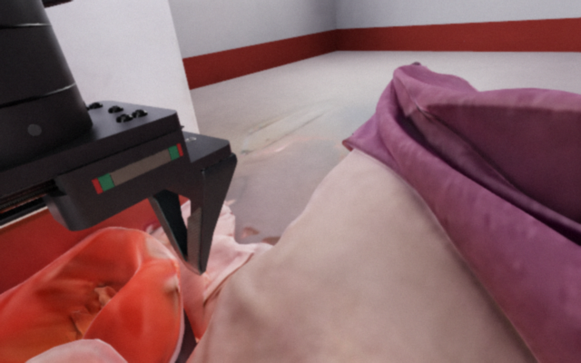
Could you figure out which of the point at column 215, row 177 and the point at column 452, row 335 is farther away? Answer: point at column 452, row 335
What is the true 3D distance from the point at column 215, row 177 to the point at column 452, row 335 (centimetres)? Leave out the unit. Answer: 17.5
Guess how far the point at column 102, row 198 is from the lens. (in centimetres) Leave out the unit. Answer: 10.0
Distance of the point at column 297, row 252 from the lens (centimetres)? Leave out the unit. Answer: 28.9
